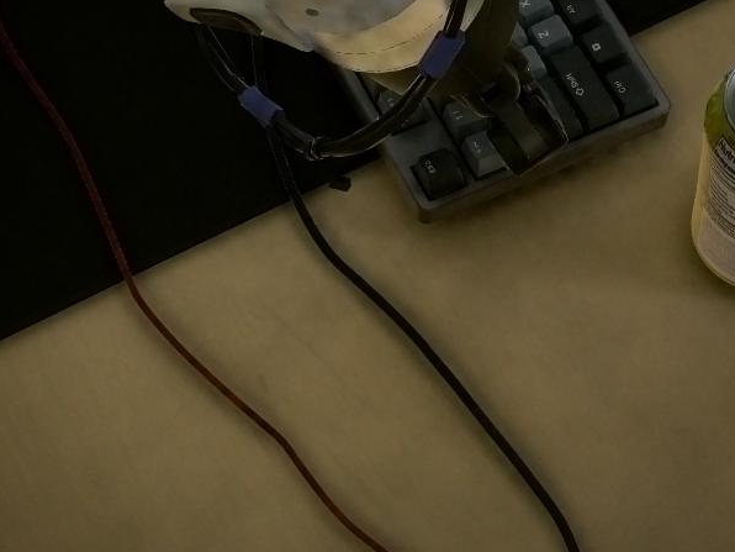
Q1. I'd like to know the distance between the red mouse cable at pixel (90, 185) and the surface at (284, 84). [mm] Don't use digits.
A1. One hundred five millimetres

Q2. Estimate the camera's range to the surface at (276, 161). [mm] Don't use digits.
A2. One thousand one hundred fifty-seven millimetres

Q3. Tell me the distance from the camera to the keyboard cable at pixel (364, 285). [mm] Don't use digits.
A3. One thousand one hundred twenty-nine millimetres

Q4. i need the depth for the surface at (284, 84)
[mm] Don't use digits.
A4. One thousand one hundred eighty-one millimetres

Q5. Depth to the surface at (534, 300), please. [mm] Don't use digits.
A5. One thousand one hundred twenty-eight millimetres

Q6. How much distance separates the camera from the surface at (497, 120) (mm)? Don't use digits.
A6. One thousand seventy-five millimetres

Q7. Which one is closer to the lens, the surface at (569, 416) or the surface at (359, 146), in this image?
A7. The surface at (359, 146)

Q8. For this image, determine the depth of the red mouse cable at pixel (90, 185). [mm] Don't use digits.
A8. One thousand one hundred fifty-six millimetres

